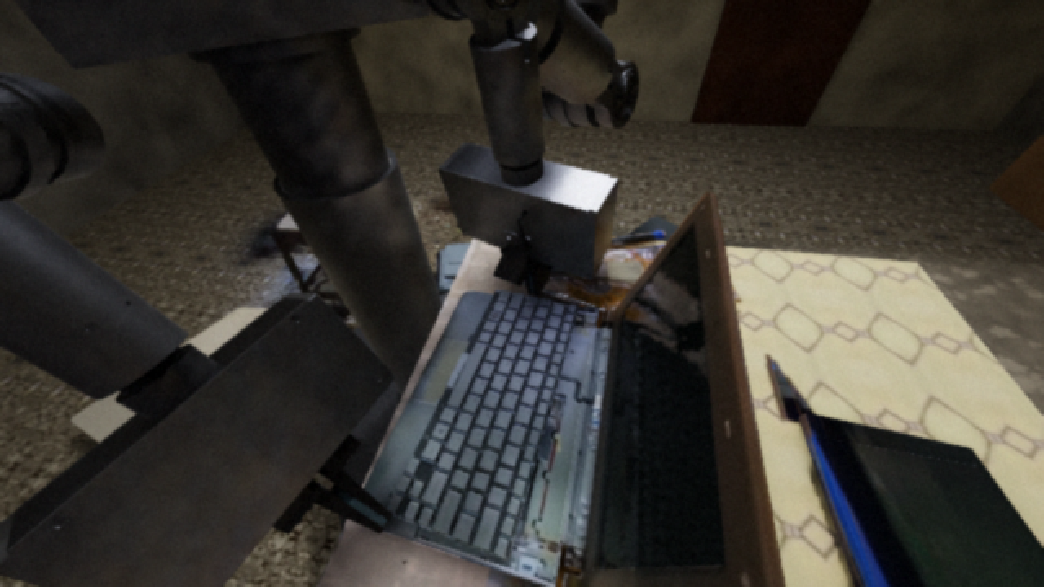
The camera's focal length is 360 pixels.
The physical length of the grey laptop keyboard comes to roughly two hundred forty-eight millimetres.
The width across the grey laptop keyboard works out to one hundred nine millimetres.
Judging by eye, the grey laptop keyboard is three hundred eleven millimetres from the camera.
